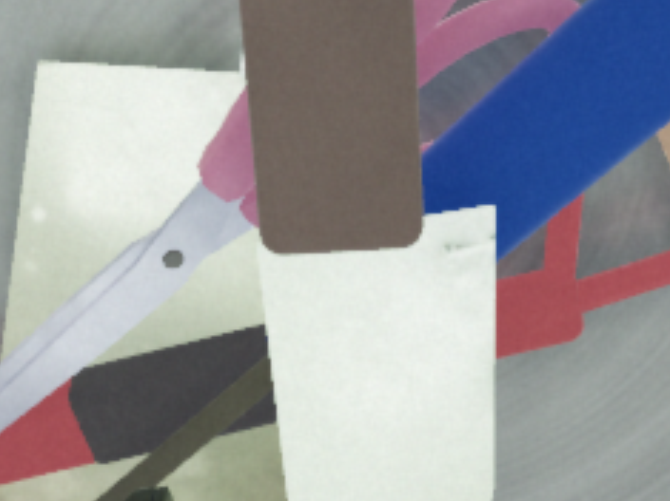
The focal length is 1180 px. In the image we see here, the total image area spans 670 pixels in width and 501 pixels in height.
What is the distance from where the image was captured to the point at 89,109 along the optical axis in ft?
0.753

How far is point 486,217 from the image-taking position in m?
0.205

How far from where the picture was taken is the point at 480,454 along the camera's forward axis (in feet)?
0.724

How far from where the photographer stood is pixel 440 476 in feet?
0.730

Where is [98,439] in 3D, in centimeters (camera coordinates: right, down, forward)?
(-5.0, 4.0, 25.5)

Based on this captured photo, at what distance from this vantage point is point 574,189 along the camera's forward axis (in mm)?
216

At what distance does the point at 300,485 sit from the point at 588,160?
0.080 metres

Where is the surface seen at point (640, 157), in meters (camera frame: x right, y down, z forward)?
(0.065, -0.020, 0.251)

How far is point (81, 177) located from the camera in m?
0.237

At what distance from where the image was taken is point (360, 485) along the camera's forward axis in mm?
223

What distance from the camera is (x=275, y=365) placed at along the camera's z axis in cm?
21.5
